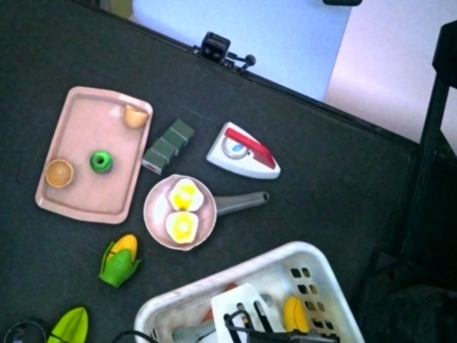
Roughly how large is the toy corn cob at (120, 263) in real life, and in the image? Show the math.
True span ≈ 5.6 cm
Edge pixels: (105, 281), (131, 251)
Apparent span = sqrt((131 - 105)^2 + (281 - 251)^2) = 40 px
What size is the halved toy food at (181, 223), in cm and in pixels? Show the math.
True span ≈ 5.1 cm
Edge pixels: (181, 211), (181, 244)
Apparent span = 244 - 211 = 33 px
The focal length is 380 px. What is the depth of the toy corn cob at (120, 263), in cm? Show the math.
Depth = focal length * true span / apparent span = 380 * 5.6 / 40 = 53.2 cm
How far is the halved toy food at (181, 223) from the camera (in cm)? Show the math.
Depth = focal length * true span / apparent span = 380 * 5.1 / 33 = 58.7 cm
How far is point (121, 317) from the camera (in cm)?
58.0
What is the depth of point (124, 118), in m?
0.636
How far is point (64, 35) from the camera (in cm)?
69.4
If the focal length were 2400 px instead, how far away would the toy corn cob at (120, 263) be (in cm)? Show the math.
Depth = focal length * true span / apparent span = 2400 * 5.6 / 40 = 336.0 cm
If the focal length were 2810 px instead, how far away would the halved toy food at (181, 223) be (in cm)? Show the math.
Depth = focal length * true span / apparent span = 2810 * 5.1 / 33 = 434.3 cm
